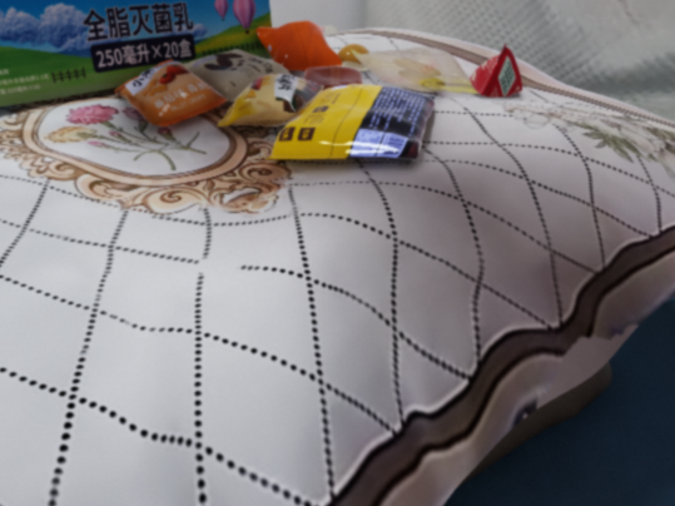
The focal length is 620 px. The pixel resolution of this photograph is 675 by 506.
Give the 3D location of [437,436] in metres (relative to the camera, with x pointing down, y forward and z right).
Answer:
(0.101, 0.338, 0.055)

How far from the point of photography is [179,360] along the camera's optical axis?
285 mm

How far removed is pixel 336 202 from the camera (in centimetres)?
39.2

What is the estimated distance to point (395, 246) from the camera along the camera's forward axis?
370 millimetres

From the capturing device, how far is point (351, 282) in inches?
13.53

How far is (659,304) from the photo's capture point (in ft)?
1.43

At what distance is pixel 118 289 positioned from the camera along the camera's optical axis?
329 millimetres

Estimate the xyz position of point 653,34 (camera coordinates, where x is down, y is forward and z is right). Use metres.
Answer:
(-0.485, 1.395, 0.700)

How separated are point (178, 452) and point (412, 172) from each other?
26.2 centimetres

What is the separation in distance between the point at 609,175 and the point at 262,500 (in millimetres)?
364

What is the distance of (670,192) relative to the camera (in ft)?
1.59

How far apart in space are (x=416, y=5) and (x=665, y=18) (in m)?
0.72

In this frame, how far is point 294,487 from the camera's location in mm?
265

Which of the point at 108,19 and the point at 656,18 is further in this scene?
the point at 656,18

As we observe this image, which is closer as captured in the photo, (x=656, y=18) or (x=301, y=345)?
(x=301, y=345)

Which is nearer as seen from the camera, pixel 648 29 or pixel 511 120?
pixel 511 120

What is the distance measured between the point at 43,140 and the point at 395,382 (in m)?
0.37

